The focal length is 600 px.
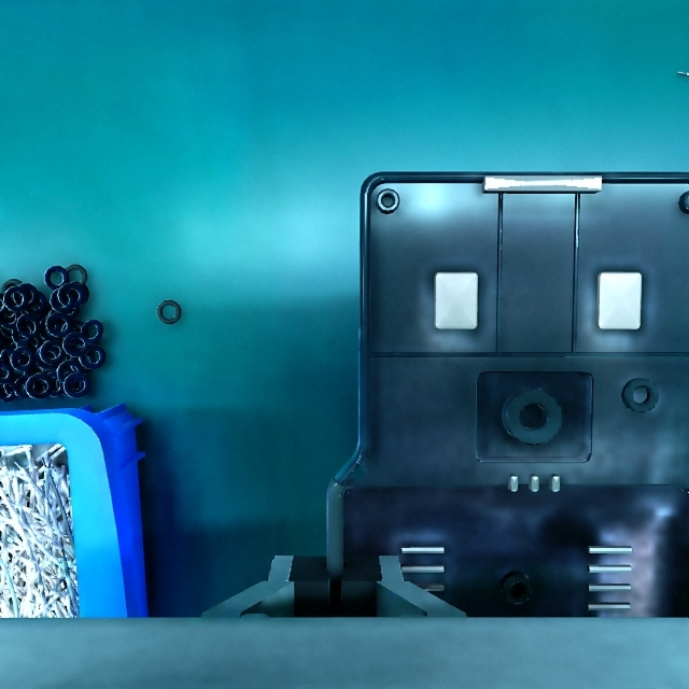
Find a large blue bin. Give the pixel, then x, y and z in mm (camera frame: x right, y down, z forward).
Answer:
(96, 445), at (-88, 36, 213)

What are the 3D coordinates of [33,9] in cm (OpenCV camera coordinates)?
(-14.1, -15.2, 27.3)

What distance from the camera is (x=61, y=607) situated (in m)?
0.26

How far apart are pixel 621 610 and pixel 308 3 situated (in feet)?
0.88

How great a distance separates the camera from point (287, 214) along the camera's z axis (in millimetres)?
278

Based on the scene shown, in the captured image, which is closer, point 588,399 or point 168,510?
point 588,399

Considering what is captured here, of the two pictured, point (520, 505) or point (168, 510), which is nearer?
point (520, 505)

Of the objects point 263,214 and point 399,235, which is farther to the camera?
point 263,214

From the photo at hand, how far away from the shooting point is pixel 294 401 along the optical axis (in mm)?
283

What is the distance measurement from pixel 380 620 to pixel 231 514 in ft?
0.63

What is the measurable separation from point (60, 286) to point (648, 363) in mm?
243

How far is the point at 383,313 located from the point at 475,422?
34 mm

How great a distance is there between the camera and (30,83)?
275 mm

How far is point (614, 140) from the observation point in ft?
0.91

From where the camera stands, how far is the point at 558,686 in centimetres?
8.7

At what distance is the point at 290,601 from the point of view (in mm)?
138

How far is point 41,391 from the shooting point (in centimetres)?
27.8

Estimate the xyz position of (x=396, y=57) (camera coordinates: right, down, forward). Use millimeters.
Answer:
(24, -131, 274)
